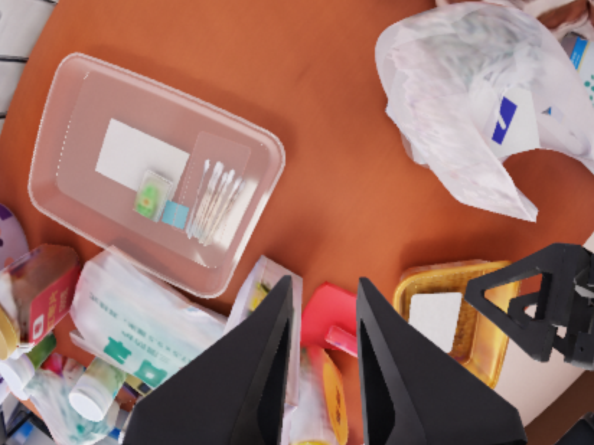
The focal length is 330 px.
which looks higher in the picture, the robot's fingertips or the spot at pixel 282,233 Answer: the spot at pixel 282,233
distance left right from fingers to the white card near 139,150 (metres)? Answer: left by 0.179
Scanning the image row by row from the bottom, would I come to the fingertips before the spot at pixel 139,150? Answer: yes
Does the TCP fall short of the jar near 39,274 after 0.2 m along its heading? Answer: no
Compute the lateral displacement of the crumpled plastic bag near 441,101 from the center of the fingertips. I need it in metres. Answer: right by 0.076
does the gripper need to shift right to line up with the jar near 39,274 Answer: no
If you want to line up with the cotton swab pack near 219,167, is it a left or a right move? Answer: left
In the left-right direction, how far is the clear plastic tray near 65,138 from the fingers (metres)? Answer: left by 0.277
